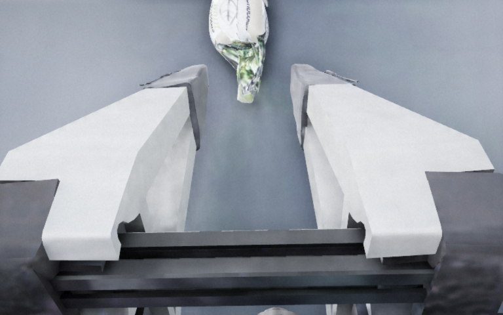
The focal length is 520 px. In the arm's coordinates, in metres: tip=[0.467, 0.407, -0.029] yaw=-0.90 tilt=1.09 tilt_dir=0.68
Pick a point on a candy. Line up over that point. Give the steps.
Candy: pixel (244, 62)
Going straight down, the gripper lands at: (253, 128)
Gap right in the image ≈ -0.002 m
Gap up in the image ≈ 0.018 m
Image right, in the arm's axes = (cos(yaw), sin(yaw)) = (cos(-0.90), sin(-0.90)) = (0.622, -0.783)
Image up, in the arm's axes = (-sin(yaw), cos(yaw)) = (0.783, 0.622)
Move = gap right × image right + gap up × image up = -0.002 × (0.622, -0.783) + 0.018 × (0.783, 0.622) = (0.013, 0.013) m
Goal = tip + move = (0.467, 0.407) + (0.013, 0.013) = (0.480, 0.420) m
Distance to move = √(0.013² + 0.013²) = 0.018 m
Lined up to begin with (within 0.02 m)? 0.018 < 0.02, so yes
